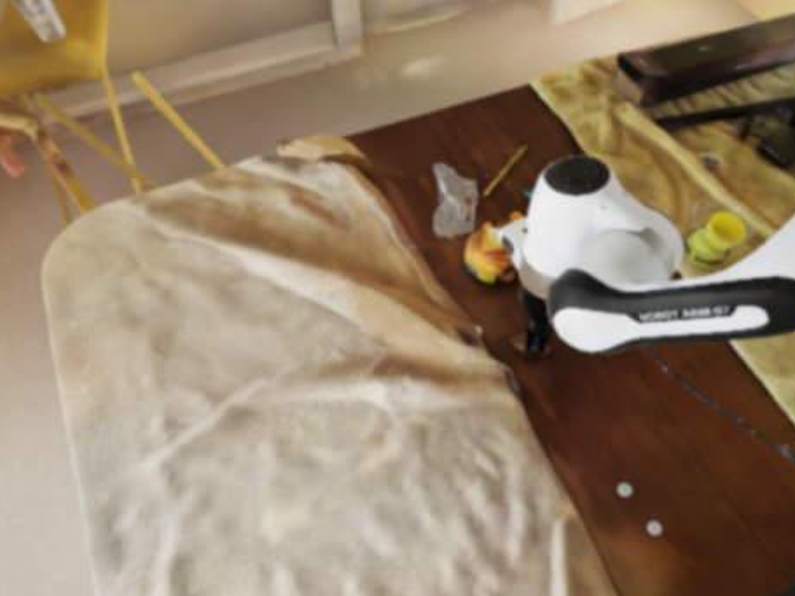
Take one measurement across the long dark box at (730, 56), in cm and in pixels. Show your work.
Real span ≈ 10.2 cm
Edges: (725, 31), (736, 80)
Span in pixels = √((736 − 725)² + (80 − 31)²) = 50 px
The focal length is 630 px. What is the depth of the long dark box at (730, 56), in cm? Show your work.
Distance from the camera = focal length × real span / span in pixels = 630 × 10.2 / 50 = 128.5 cm
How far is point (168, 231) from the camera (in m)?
1.064
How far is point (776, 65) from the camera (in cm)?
135.7
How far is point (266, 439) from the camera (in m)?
0.874
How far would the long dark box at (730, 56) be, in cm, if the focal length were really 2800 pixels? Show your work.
Distance from the camera = focal length × real span / span in pixels = 2800 × 10.2 / 50 = 571.2 cm
